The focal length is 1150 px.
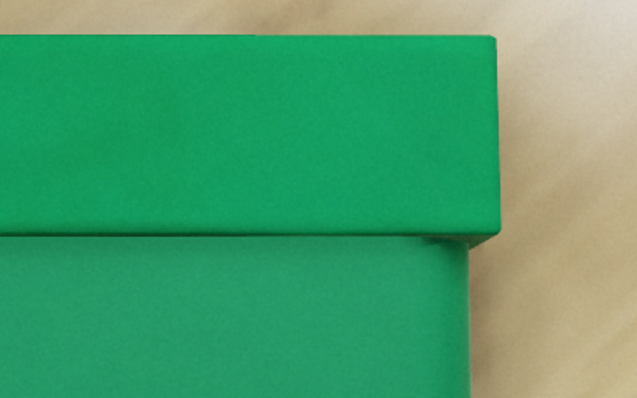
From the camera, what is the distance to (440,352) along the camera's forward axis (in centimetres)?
10.7

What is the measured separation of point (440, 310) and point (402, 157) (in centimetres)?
1.5

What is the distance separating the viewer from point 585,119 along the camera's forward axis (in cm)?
14.5

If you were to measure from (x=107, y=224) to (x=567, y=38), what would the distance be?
7.1 cm

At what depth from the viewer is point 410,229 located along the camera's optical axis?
106 mm

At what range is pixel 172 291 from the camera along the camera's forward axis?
10.5 cm

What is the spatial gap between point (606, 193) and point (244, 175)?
55 mm

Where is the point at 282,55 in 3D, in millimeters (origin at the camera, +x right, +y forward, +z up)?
(-3, 108, 13)

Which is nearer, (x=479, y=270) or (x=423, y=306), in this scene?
(x=423, y=306)

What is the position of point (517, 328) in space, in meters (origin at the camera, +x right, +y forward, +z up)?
(0.023, 0.136, -0.015)

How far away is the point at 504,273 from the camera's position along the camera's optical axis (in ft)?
0.452

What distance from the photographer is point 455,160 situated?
10.7cm

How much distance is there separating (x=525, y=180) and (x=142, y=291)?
56 millimetres

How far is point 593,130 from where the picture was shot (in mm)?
144

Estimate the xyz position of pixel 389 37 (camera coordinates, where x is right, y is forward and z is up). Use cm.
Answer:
(0.7, 10.9, 1.5)

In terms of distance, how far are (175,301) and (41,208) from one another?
0.049 feet

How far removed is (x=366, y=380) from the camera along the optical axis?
105 millimetres

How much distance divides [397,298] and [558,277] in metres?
0.038

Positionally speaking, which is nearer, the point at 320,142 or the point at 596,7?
the point at 320,142

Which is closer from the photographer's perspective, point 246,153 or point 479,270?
point 246,153

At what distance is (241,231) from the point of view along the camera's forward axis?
0.105 m
